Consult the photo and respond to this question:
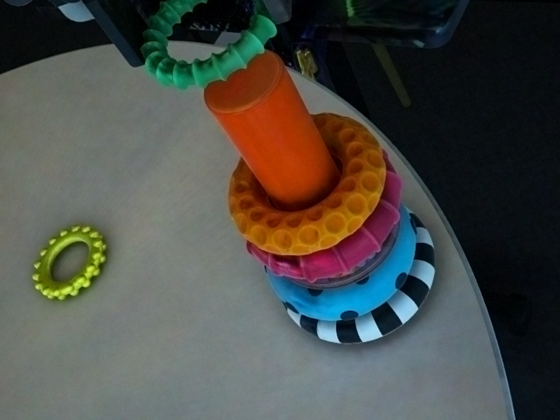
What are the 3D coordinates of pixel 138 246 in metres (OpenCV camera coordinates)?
(-0.116, 0.030, 0.538)

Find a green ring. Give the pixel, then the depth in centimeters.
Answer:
(184, 78), 26.1 centimeters

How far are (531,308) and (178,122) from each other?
1083mm

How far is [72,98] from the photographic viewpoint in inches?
27.30

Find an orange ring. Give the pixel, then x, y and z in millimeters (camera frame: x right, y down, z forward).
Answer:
[278, 225], at (-1, 8, 331)

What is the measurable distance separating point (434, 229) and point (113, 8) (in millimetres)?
265

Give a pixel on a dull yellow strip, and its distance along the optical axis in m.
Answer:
(389,70), 1.824 m

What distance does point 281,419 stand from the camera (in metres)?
0.408

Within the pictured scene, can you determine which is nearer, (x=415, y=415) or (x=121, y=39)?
(x=121, y=39)

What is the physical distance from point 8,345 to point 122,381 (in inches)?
4.89

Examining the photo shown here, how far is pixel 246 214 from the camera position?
344mm

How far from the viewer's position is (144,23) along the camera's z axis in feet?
0.938

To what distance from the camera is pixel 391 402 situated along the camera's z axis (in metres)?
0.388

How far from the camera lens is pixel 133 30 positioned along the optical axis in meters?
0.275

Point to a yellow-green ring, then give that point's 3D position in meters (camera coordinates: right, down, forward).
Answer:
(53, 250), at (-0.193, 0.035, 0.560)

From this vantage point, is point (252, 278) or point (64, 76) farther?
point (64, 76)

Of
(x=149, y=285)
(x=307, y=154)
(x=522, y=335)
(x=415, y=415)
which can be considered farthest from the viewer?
(x=522, y=335)

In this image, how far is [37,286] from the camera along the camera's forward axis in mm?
538

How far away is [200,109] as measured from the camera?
604 mm

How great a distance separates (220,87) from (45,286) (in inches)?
12.20

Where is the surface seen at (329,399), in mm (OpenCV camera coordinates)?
(30, 116, 404)
